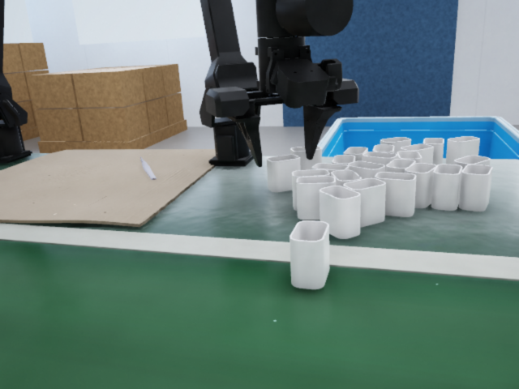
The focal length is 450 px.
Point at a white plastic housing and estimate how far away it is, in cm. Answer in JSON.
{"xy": [276, 164], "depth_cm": 58.4}
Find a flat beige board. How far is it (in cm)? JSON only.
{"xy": [106, 183], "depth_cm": 66.8}
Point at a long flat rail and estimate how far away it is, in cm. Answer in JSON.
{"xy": [177, 245], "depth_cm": 45.4}
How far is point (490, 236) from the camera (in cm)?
43.4
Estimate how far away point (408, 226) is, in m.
0.47
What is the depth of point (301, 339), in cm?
30.2
